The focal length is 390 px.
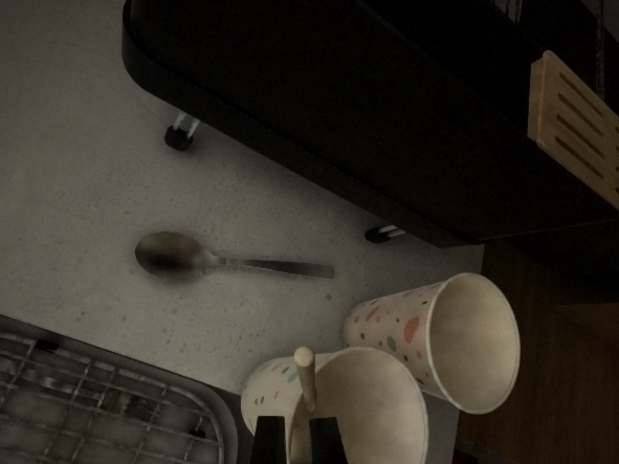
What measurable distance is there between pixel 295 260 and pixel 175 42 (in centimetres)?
18.9

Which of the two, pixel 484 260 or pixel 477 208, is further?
pixel 484 260

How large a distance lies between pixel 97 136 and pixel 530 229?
0.30 meters

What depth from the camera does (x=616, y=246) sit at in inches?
63.91

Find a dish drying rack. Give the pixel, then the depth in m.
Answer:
(424,229), 0.305 m

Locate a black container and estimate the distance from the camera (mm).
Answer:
[354, 45], 162 mm

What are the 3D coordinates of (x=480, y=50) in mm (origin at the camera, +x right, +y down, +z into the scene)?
(93, -99, 217)

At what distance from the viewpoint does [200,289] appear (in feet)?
0.93

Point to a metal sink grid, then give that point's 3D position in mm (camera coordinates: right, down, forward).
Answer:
(195, 436), at (-136, 240, 454)

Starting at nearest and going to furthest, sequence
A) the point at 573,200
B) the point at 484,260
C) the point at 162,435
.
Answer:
the point at 573,200
the point at 162,435
the point at 484,260

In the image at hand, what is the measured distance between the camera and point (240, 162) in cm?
31.9

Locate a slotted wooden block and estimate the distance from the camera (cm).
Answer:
[552,124], 19.6 cm

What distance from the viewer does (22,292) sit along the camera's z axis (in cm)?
22.9

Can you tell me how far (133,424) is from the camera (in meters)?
0.45

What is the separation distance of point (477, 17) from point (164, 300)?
0.828ft

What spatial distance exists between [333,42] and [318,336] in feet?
0.76

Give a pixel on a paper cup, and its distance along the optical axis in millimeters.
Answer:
(456, 330), 315 millimeters

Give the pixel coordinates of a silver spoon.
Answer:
[175, 247]

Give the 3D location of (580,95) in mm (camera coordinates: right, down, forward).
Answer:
(148, -75, 220)

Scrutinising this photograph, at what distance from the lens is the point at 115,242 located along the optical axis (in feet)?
0.85

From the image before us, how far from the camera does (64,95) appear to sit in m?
0.26

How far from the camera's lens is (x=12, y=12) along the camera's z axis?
25.6 centimetres

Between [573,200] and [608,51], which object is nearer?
[573,200]
